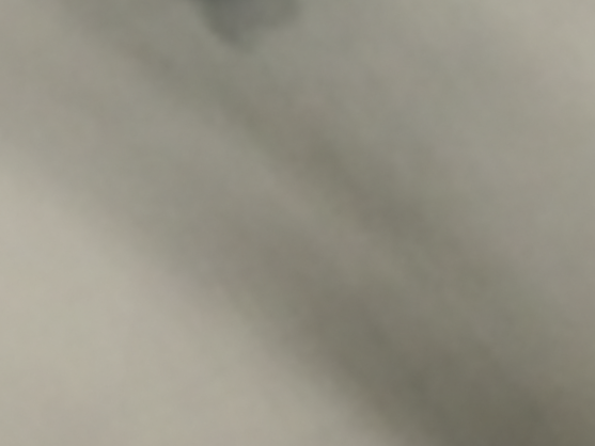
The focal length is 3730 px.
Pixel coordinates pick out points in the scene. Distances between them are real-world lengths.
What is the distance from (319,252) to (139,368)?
0.174 feet

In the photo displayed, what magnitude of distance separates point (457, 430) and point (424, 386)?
0.01 metres

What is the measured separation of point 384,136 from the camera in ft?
2.94

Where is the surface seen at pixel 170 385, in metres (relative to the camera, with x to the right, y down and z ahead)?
(-0.029, 0.037, 0.859)

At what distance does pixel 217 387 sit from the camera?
86.0 centimetres

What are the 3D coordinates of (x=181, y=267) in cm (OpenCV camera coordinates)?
(-2.7, 1.0, 87.5)

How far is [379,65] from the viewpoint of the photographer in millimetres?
906

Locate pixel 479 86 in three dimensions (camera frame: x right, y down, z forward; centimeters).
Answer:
(4.4, -3.3, 90.6)

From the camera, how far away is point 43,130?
889mm

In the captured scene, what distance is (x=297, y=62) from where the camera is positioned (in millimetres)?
905

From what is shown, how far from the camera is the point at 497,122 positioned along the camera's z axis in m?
0.90

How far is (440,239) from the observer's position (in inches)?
34.82

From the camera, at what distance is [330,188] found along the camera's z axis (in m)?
0.89

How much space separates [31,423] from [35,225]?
0.05 m

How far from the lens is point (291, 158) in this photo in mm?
892

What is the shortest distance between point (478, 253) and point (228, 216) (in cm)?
6.0
